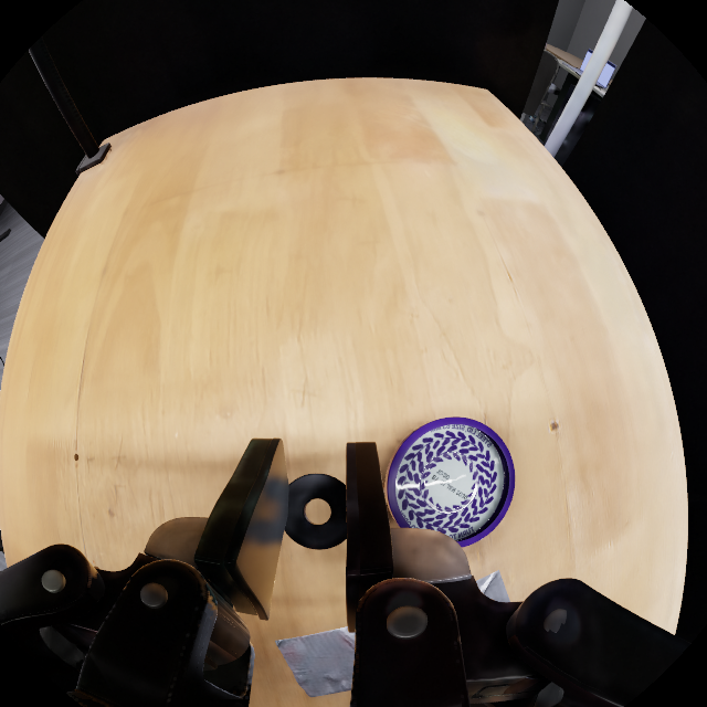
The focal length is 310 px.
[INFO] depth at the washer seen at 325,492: 73 mm
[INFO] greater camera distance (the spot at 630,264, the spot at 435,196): the spot at 630,264
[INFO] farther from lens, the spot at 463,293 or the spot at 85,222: the spot at 85,222
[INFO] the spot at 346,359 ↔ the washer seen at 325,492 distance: 95 mm
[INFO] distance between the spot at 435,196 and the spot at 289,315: 144 mm
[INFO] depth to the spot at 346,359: 162 mm
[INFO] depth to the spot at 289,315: 170 mm
